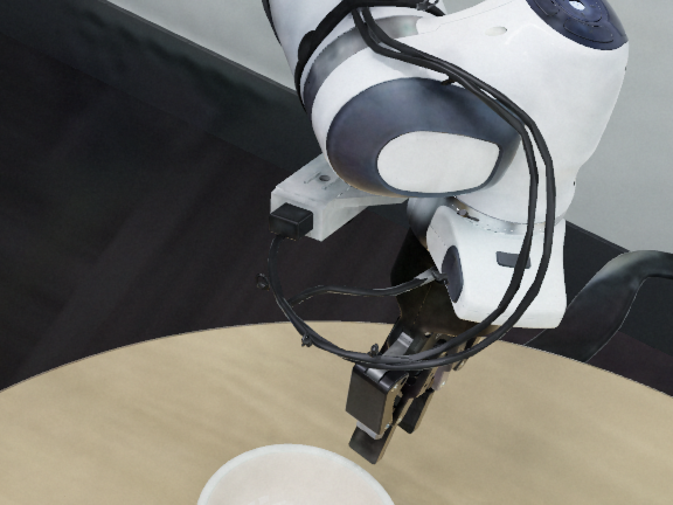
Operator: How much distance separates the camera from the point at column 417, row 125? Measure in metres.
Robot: Approximately 1.78 m.
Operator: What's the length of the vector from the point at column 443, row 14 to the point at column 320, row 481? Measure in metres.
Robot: Approximately 0.37 m.
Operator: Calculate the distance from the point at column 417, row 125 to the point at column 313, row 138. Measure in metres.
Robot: Approximately 1.43 m.
